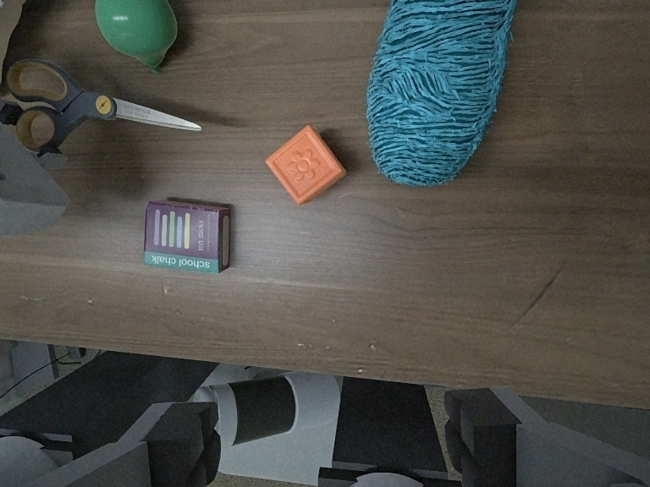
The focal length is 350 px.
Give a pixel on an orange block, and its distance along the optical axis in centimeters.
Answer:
(309,151), 32.5 centimeters

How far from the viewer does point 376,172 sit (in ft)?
1.223

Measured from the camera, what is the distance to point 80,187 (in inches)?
16.48

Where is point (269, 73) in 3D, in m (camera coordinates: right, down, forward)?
(-0.059, -0.181, 0.371)

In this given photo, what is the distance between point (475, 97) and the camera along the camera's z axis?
0.884ft

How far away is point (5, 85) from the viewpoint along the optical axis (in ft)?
1.347

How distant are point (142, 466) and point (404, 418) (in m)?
0.520

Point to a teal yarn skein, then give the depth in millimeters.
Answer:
(432,127), 276 millimeters

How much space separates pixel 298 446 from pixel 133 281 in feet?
2.578

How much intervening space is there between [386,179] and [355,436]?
0.350 m

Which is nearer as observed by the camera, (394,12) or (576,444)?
(576,444)

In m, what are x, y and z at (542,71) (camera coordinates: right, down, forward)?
(0.211, -0.167, 0.339)

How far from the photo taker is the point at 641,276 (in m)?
0.356

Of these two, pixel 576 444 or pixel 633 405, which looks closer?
pixel 576 444

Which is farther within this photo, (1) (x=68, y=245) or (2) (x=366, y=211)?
(1) (x=68, y=245)

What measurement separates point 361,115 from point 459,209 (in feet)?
0.469

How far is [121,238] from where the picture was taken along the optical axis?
42.2 cm

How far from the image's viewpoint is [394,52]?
28.0 centimetres

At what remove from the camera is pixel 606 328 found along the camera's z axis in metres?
0.368
